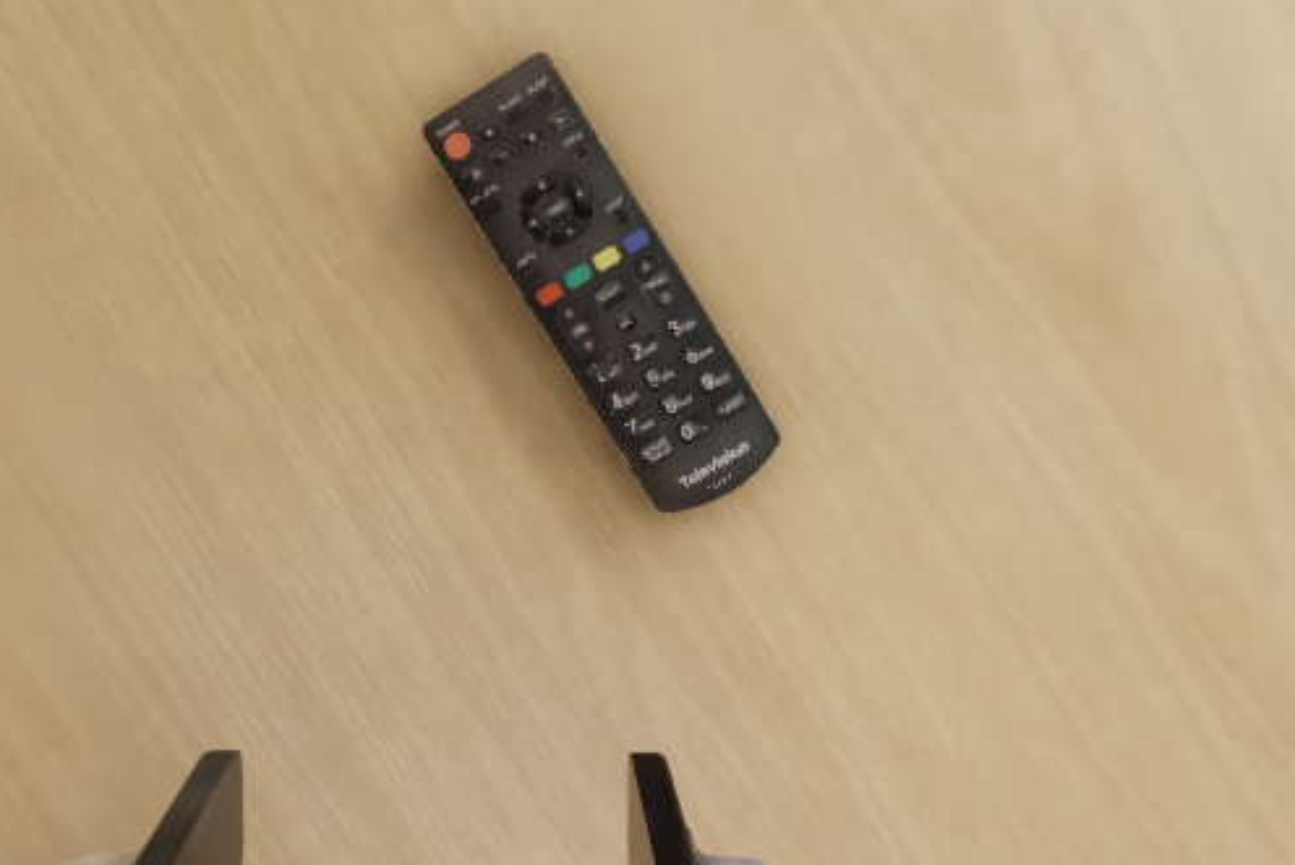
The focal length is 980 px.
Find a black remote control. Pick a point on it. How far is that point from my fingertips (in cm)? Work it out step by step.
Where the fingertips would meet: at (437, 785), depth ≈ 17.7 cm
Black remote control: at (654, 395), depth ≈ 33.1 cm
Ahead = object depth - fingertip depth = 33.1 - 17.7 = 15.4 cm
Right of the fingertips ≈ 6.1 cm
Down from the fingertips ≈ -7.0 cm
Straight-line distance = √(ahead² + right² + down²) = √(15.4² + 6.1² + (-7.0)²) = 18.0 cm
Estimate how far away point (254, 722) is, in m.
0.36
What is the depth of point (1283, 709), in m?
0.37
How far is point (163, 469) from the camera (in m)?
0.35
